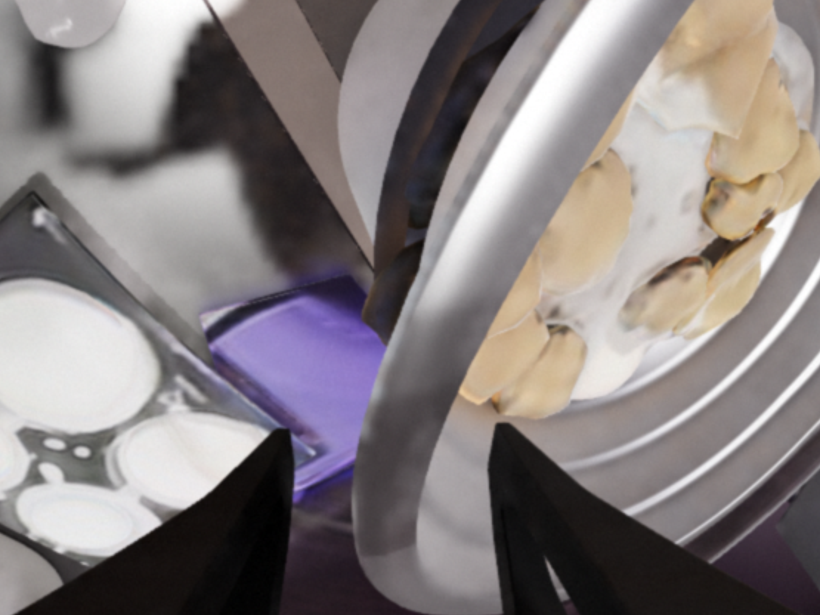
Tell me the distance from the camera to the beige food seen at (550, 389).
The distance between the camera and the beige food seen at (550, 389) comes out to 248mm.
How deep is the dark square tray seen at (56, 444) relative to the fingertips, in the gripper's pointing direction?
The fingertips would draw level with the dark square tray seen at (56, 444) after a forward move of 156mm.
How much should the claw move across and up or down to aim at the dark square tray seen at (56, 444)?
To center the dark square tray seen at (56, 444) on the tool axis, the gripper moves 244mm to the left and 172mm down.
How much reach is still needed along the approach axis to get level with the surface at (408, 212)?
The approach-axis offset between the TCP and the surface at (408, 212) is 72mm.
to reach the surface at (132, 515) do the jaws go right? Write 1 for yes and 0 for no.
0
